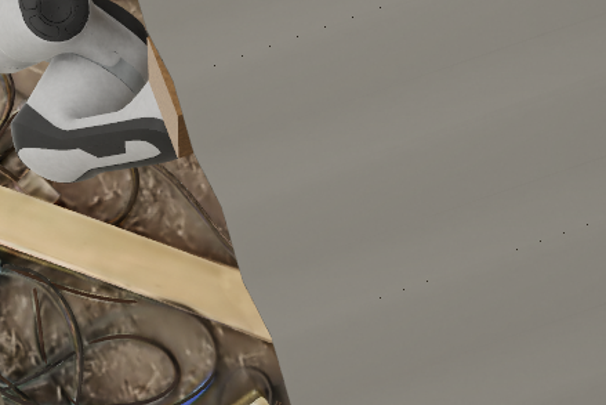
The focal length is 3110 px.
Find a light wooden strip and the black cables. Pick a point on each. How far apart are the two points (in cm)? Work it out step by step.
Light wooden strip: at (144, 264), depth ≈ 418.9 cm
Black cables: at (185, 404), depth ≈ 414.6 cm
Difference in the image plane ≈ 19.1 cm
Depth difference = 418.9 − 414.6 = 4.3 cm
Total distance = √(difference in the image plane² + depth difference²) = √(19.1² + 4.3²) = 19.6 cm
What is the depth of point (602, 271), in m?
1.65
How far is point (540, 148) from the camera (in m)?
1.67
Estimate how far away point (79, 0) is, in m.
3.10
